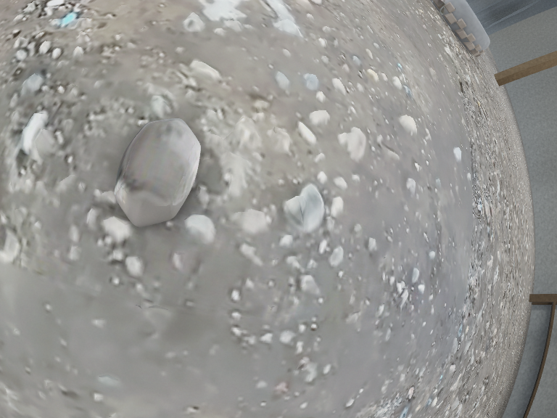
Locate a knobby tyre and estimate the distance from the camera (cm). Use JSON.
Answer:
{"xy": [475, 42], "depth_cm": 69.3}

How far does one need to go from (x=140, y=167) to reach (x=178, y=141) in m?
0.027

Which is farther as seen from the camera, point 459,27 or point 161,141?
point 459,27

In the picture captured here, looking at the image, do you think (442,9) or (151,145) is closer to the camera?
(151,145)

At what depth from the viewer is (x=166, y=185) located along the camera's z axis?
0.128m

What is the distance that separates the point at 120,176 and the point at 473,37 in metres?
1.293

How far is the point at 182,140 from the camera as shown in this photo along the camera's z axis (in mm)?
135

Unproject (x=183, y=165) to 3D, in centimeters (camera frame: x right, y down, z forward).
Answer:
(-5.4, -2.5, 13.5)

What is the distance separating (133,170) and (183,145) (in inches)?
1.27

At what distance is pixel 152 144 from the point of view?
0.411 feet

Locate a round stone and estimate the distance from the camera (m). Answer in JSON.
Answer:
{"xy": [174, 151], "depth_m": 0.131}

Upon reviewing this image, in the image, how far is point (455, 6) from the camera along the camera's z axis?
23.54 inches

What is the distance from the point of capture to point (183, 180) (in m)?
0.137

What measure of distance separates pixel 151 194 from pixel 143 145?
2.8 cm

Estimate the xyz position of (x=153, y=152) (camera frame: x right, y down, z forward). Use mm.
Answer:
(-69, -31, 125)

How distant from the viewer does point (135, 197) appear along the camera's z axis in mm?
121

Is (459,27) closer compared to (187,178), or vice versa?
(187,178)

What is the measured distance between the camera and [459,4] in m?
0.585

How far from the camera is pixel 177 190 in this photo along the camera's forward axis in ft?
0.440
